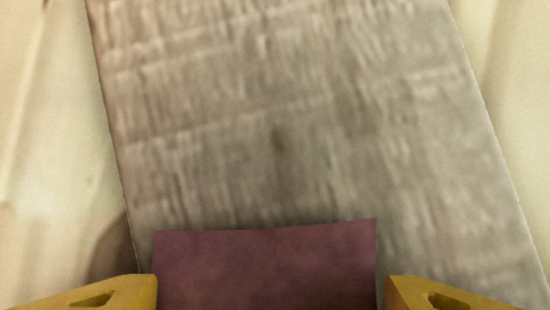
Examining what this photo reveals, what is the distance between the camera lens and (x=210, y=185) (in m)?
0.11

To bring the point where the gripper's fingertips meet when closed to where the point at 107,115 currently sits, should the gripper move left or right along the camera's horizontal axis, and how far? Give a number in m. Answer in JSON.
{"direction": "left", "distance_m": 0.031}

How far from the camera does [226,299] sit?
0.10m

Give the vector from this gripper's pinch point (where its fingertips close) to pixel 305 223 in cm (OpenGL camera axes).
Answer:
(0.7, 1.2, -0.8)

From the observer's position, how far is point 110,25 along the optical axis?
0.11 meters

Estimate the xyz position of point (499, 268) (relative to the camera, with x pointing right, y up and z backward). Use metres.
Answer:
(0.040, -0.020, -0.100)

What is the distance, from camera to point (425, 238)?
0.10 meters

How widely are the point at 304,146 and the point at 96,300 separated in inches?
1.78

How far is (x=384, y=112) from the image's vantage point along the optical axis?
107mm

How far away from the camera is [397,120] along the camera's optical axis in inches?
4.20

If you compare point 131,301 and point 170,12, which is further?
point 170,12

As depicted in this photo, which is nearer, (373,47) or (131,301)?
(131,301)

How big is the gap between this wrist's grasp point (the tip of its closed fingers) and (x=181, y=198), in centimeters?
2.5

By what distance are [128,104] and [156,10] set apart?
0.02 meters

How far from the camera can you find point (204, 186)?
106mm

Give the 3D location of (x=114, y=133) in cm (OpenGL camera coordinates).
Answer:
(-3.1, 0.4, -11.0)

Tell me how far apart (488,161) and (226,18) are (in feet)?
0.19

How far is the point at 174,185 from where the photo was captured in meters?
0.11

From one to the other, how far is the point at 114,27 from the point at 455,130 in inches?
2.73

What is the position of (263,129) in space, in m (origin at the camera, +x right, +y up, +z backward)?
(-0.002, 0.005, -0.108)

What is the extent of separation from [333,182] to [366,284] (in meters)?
0.02

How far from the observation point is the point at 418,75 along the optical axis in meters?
0.11

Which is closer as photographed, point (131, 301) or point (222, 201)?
point (131, 301)
